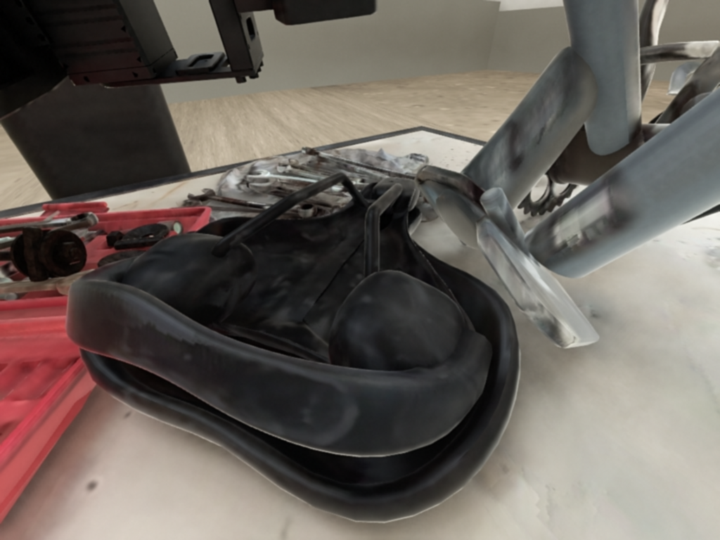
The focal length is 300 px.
Q: Of pixel 375,195 and the black saddle at 413,382, which is a longer way from the camera? Answer in JSON.
A: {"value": "pixel 375,195"}
Q: Looking from the camera, how much further away is the dark wrench at 205,197 than the dark bolt at 46,252? Use cm. Answer in JSON.
A: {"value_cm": 14.1}
Q: Which is farther away in this picture, pixel 230,284 or the dark clamp at 131,243? Answer in JSON.
A: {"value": "dark clamp at 131,243"}
Q: Depth reading at pixel 59,97? Use cm. Answer in JSON.
A: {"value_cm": 35.3}
Q: I want to know how far pixel 472,301 is from the camera. Use cm. Answer in JSON.
A: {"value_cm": 13.9}
